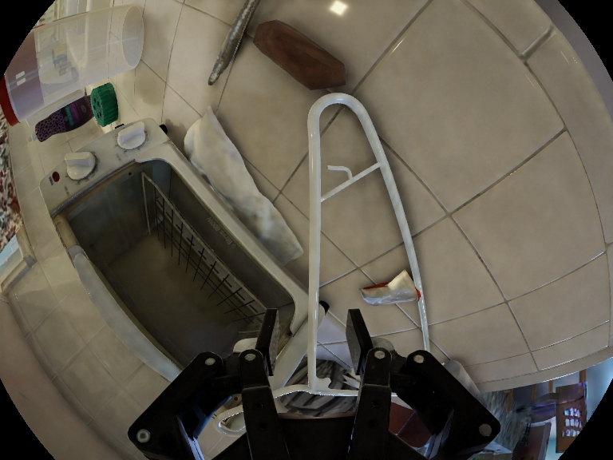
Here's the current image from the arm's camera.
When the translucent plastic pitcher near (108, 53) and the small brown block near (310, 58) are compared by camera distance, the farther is the translucent plastic pitcher.
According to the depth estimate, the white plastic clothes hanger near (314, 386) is 179 mm from the camera.
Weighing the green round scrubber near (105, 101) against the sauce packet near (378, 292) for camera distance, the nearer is the sauce packet.
